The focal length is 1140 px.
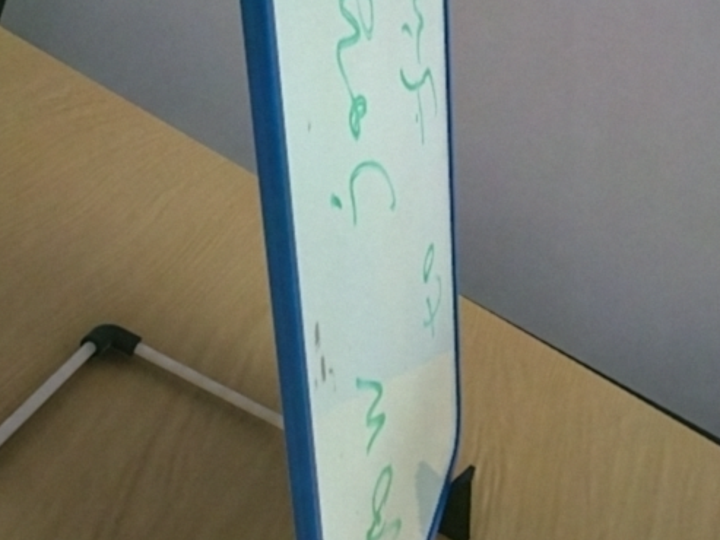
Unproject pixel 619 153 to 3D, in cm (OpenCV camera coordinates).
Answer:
(15.3, -6.8, 67.4)

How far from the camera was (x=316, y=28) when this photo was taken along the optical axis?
25.6cm

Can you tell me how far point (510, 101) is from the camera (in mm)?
678

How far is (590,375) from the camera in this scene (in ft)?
2.108

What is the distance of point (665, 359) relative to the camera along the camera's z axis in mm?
713

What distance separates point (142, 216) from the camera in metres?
0.562

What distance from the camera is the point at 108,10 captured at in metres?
0.718

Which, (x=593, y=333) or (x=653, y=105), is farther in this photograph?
(x=593, y=333)

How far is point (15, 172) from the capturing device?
21.35 inches

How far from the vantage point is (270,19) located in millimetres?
220

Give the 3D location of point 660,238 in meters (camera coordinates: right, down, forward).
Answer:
(0.181, -0.019, 0.686)

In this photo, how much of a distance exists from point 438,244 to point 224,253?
0.580ft

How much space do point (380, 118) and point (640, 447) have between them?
34.1cm

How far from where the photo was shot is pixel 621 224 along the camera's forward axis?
68.9cm

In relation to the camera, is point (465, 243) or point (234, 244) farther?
point (465, 243)

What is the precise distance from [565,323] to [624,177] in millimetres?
101

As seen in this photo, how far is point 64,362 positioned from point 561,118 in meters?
0.353

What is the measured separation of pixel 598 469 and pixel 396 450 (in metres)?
0.234

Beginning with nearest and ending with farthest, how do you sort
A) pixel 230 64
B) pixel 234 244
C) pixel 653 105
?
1. pixel 234 244
2. pixel 653 105
3. pixel 230 64

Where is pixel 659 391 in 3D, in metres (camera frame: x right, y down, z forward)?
(0.190, 0.078, 0.721)

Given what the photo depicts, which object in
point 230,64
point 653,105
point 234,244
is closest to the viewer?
point 234,244

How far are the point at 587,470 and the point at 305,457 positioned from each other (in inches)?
13.02

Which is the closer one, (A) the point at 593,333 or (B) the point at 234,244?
(B) the point at 234,244
